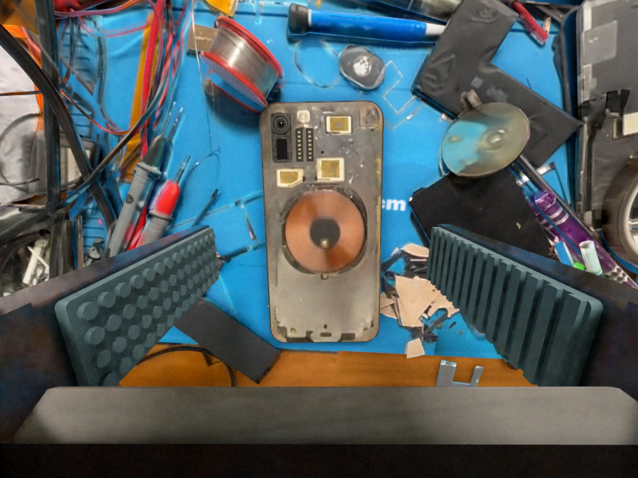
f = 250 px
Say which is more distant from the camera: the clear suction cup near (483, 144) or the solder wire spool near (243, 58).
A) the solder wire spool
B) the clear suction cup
B
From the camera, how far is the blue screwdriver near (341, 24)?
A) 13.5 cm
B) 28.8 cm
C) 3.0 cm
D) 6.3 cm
A
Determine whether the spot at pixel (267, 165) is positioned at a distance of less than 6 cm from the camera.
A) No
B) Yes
A
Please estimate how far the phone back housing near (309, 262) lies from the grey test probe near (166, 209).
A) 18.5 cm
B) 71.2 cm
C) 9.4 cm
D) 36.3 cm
C
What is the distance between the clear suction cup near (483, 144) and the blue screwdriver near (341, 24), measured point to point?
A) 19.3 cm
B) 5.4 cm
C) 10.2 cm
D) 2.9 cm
C
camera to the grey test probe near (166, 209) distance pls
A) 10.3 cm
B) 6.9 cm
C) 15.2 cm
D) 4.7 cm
C
